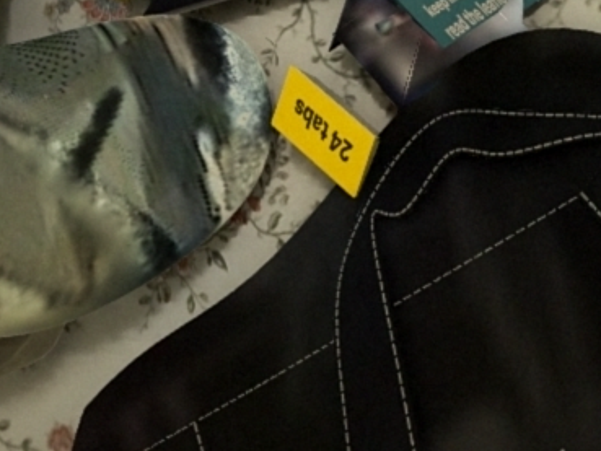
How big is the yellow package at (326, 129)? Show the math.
True span ≈ 6.3 cm
Endpoints: (281, 90), (369, 167)
Apparent span = √((369 - 281)² + (167 - 90)²) = 117 px
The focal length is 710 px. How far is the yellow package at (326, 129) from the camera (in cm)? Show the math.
Distance from the camera = focal length × true span / apparent span = 710 × 6.3 / 117 = 38.2 cm
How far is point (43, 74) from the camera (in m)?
0.356
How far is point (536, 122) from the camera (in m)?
0.344
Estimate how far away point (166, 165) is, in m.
0.380
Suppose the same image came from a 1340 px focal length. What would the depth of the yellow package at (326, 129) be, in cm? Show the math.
Distance from the camera = focal length × true span / apparent span = 1340 × 6.3 / 117 = 72.2 cm
